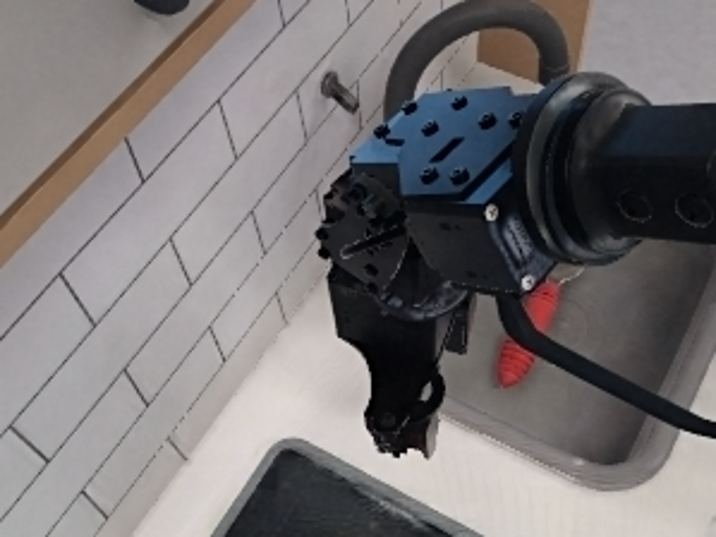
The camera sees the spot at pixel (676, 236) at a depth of two hundred millimetres.
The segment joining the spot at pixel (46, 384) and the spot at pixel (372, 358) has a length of one hundred twenty-nine millimetres.
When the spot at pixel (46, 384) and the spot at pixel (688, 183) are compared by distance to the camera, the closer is the spot at pixel (688, 183).
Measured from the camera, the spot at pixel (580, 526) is four hundred forty-four millimetres away.
